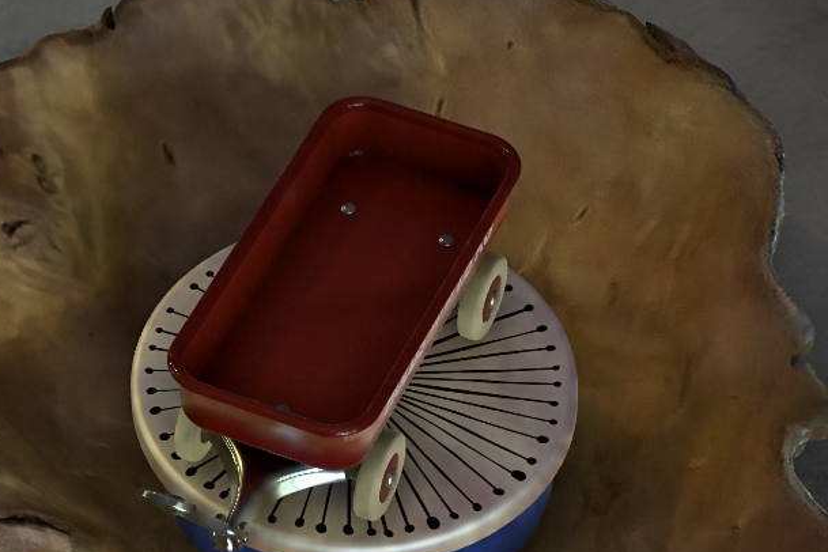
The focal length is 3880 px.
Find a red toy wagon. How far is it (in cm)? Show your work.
Position in the image: (375, 180)
Opposite edges: (221, 265), (414, 375)
Size in pixels = √((414 − 221)² + (375 − 265)²) = 222 px
Actual size ≈ 5.0 cm
Depth = focal length × actual size / size in pixels = 3880 × 5.0 / 222 = 87.4 cm
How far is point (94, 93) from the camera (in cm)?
97.2
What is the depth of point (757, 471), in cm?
89.0
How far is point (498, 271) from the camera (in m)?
0.902
